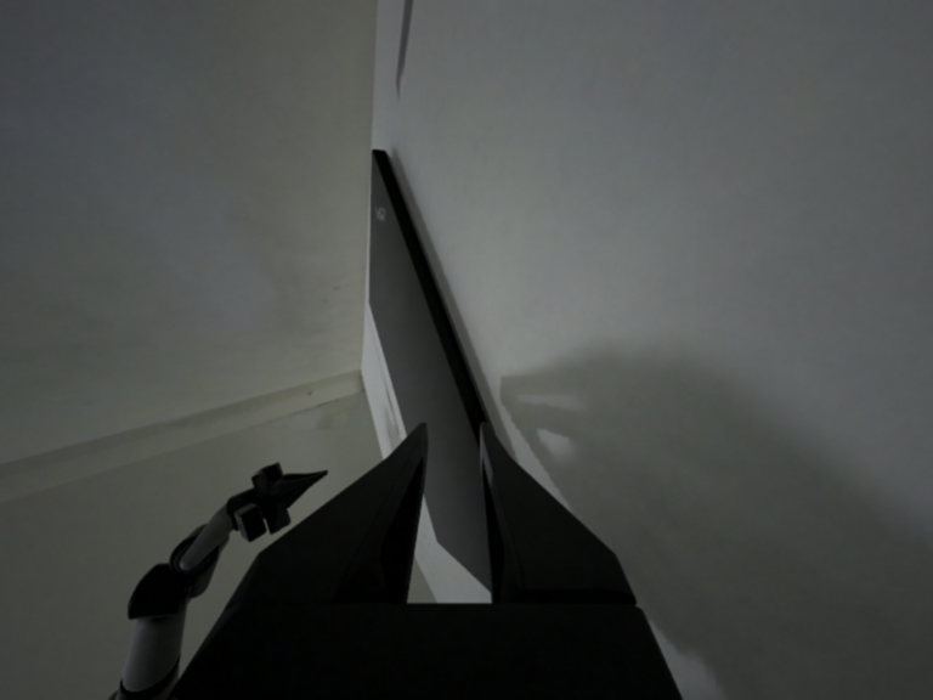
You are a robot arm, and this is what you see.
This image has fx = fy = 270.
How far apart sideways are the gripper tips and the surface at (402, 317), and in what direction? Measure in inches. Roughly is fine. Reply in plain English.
To be in line with the surface at (402, 317), the fingertips should slide 2 in left.
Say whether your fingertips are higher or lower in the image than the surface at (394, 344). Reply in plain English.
The fingertips are lower in the image.
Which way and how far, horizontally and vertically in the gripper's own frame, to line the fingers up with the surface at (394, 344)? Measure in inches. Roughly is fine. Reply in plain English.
To line the gripper up with the surface at (394, 344) in its own frame, it should move 3 in left and 1 in down.
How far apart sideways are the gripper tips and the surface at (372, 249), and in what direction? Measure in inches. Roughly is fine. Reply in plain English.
To be in line with the surface at (372, 249), the fingertips should slide 4 in left.
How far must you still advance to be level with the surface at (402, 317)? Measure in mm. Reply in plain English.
For the fingertips to be even with the surface at (402, 317), the arm must advance 117 mm.
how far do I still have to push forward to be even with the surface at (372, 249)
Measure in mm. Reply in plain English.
Measured along the approach axis, the fingertips are short of the surface at (372, 249) by 201 mm.
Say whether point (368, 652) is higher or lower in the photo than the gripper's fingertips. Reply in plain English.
In the photo, point (368, 652) appears lower than the gripper's fingertips.
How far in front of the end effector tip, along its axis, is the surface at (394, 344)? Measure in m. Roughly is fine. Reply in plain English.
Along where the gripper points, the separation between its tips and the surface at (394, 344) is 0.16 m.
